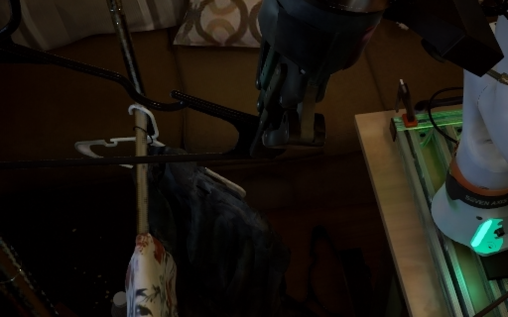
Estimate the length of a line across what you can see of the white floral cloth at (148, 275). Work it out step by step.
Real size ≈ 9.5 cm
Edge pixels: (126, 276), (176, 274)
Apparent size = √((176 − 126)² + (276 − 274)²) = 50 px
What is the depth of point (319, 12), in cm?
41.4
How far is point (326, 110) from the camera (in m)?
1.906
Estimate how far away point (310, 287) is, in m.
2.071
